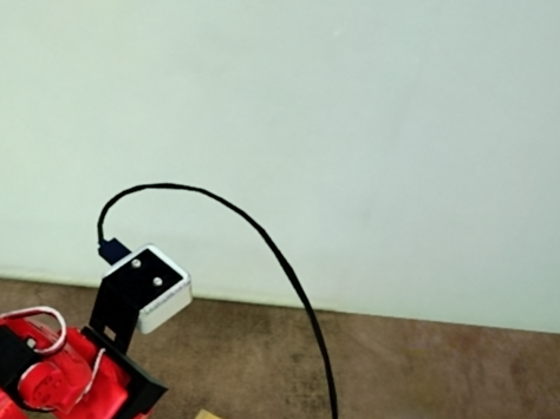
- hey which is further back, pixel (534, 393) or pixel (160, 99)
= pixel (534, 393)
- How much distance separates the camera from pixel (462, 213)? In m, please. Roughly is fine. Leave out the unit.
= 0.85
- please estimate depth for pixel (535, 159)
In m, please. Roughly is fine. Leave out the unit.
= 0.80
